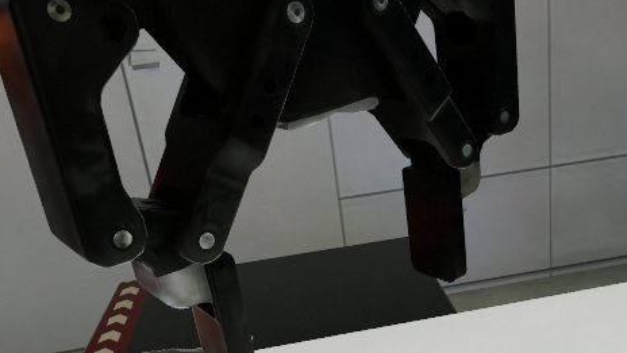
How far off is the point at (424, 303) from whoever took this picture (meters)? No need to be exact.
1.4 m
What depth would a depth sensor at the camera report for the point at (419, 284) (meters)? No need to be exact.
1.5 m
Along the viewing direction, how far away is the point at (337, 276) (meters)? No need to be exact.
1.6 m
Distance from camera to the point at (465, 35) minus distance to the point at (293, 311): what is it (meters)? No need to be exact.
-1.2 m
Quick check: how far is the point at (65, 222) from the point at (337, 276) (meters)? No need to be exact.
1.4 m
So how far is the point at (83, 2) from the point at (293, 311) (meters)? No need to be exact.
1.3 m
